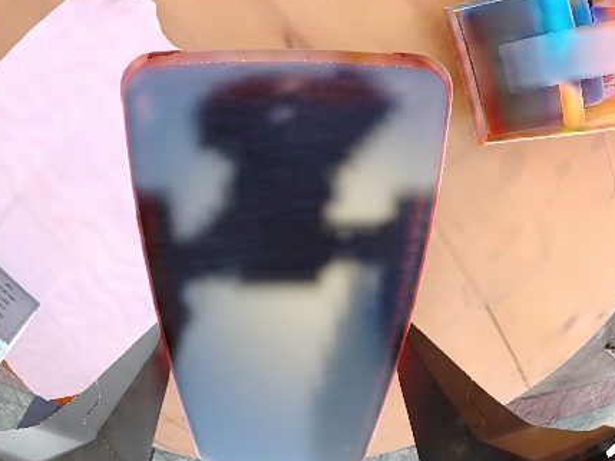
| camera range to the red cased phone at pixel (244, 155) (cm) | 8.0 |
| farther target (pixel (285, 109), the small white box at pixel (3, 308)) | small white box at pixel (3, 308) |
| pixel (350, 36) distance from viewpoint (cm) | 13.9 |
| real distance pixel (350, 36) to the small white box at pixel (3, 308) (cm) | 23.6 |
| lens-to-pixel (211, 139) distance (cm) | 7.7 |
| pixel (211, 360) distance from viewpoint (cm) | 10.9 |
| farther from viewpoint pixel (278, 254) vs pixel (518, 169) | pixel (518, 169) |
